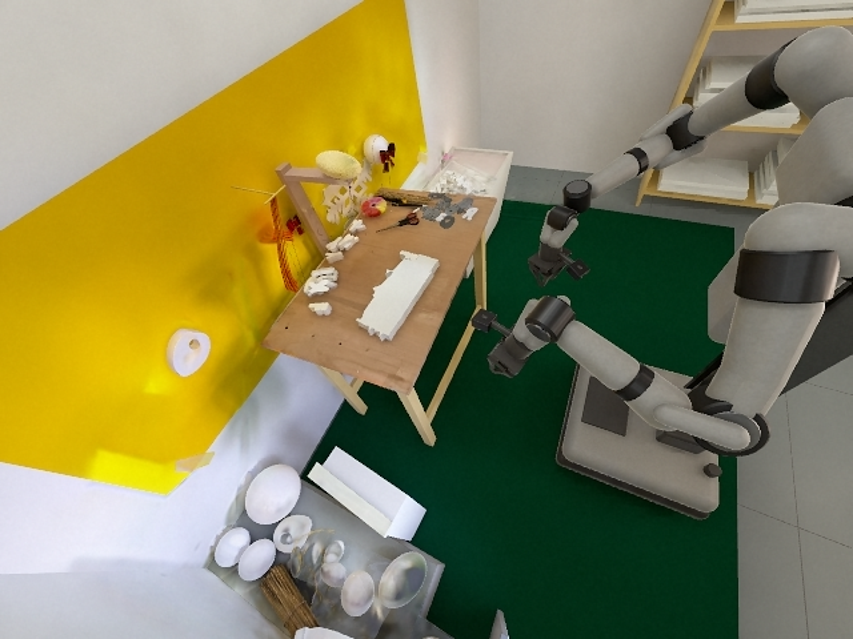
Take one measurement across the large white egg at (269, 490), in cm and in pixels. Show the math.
True size ≈ 16.9 cm
Opposite edges: (255, 477), (290, 511)
Size in pixels = √((290 − 255)² + (511 − 477)²) = 49 px
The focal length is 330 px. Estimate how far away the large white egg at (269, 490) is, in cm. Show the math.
Distance = focal length × true size / size in pixels = 330 × 16.9 / 49 = 113.8 cm
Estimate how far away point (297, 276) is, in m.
1.177
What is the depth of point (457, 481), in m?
1.368
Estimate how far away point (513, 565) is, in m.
1.183
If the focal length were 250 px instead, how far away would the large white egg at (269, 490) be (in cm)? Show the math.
Distance = focal length × true size / size in pixels = 250 × 16.9 / 49 = 86.2 cm
